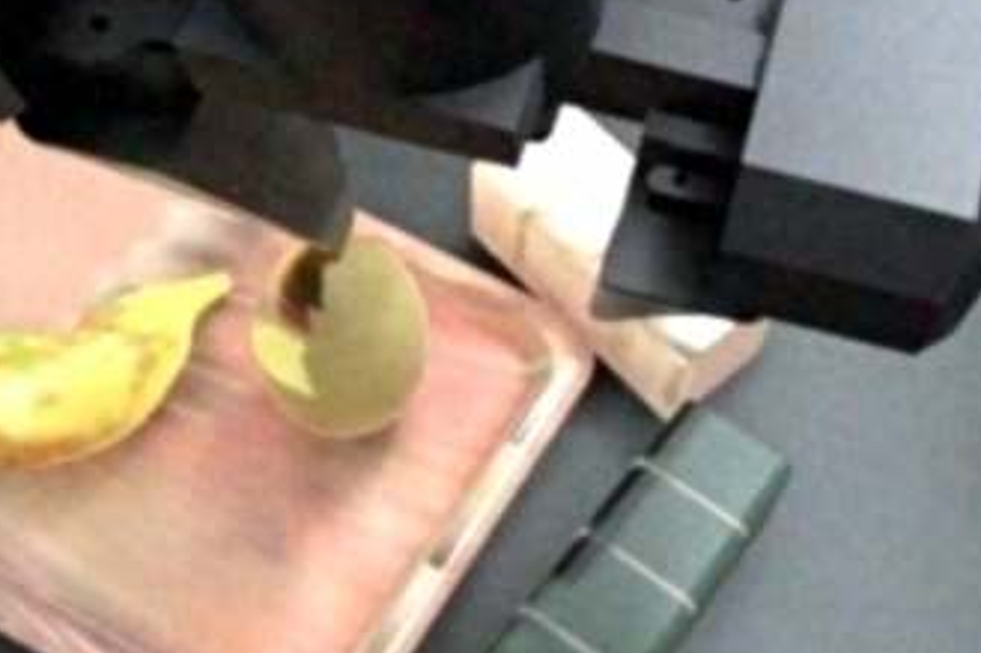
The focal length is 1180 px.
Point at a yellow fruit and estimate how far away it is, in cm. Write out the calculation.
Position in the image: (353, 320)
Edge pixels: (254, 335), (428, 335)
Span in pixels = 428 - 254 = 174 px
Actual span ≈ 4.2 cm
Distance from the camera = focal length × actual span / span in pixels = 1180 × 4.2 / 174 = 28.5 cm
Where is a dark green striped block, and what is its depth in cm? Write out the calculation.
Position in the image: (663, 573)
Edge pixels: (561, 557), (682, 641)
Span in pixels = √((682 - 561)² + (641 - 557)²) = 147 px
Actual span ≈ 3.5 cm
Distance from the camera = focal length × actual span / span in pixels = 1180 × 3.5 / 147 = 28.1 cm
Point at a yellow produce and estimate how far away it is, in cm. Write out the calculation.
Position in the image: (46, 383)
Edge pixels: (70, 331), (105, 446)
Span in pixels = √((105 - 70)² + (446 - 331)²) = 120 px
Actual span ≈ 3.1 cm
Distance from the camera = focal length × actual span / span in pixels = 1180 × 3.1 / 120 = 30.5 cm
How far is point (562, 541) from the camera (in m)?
0.324
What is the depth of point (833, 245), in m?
0.166
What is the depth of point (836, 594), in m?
0.328
